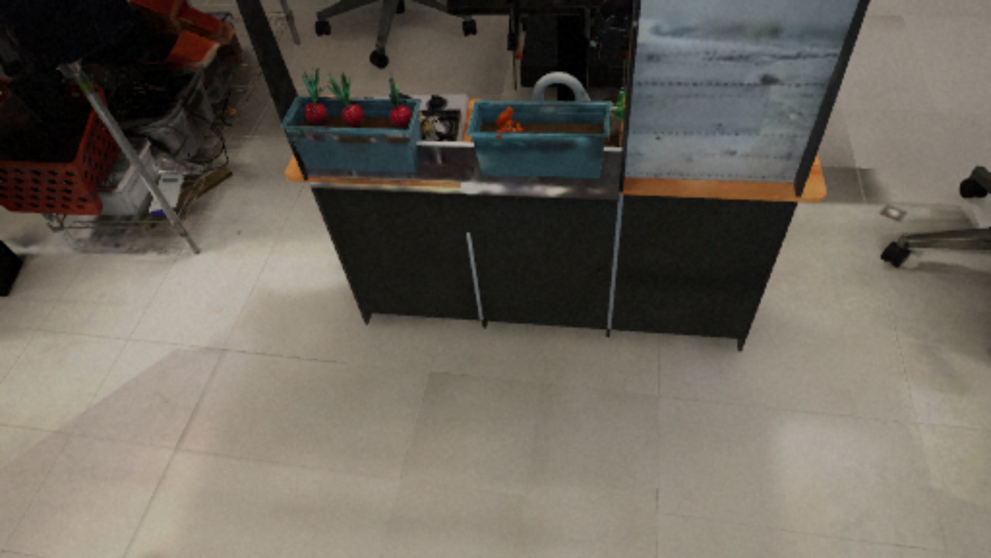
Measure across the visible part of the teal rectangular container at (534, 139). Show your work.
Real size ≈ 24.7 cm
Edges: (472, 139), (605, 139)
Size in pixels = 605 - 472 = 133 px
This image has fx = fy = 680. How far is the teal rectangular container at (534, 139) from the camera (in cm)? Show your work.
Distance = focal length · real size / size in pixels = 680 · 24.7 / 133 = 126.3 cm
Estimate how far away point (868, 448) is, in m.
1.584
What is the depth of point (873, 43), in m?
2.559
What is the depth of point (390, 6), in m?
2.724
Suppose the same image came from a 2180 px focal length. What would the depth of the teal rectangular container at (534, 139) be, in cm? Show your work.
Distance = focal length · real size / size in pixels = 2180 · 24.7 / 133 = 404.9 cm
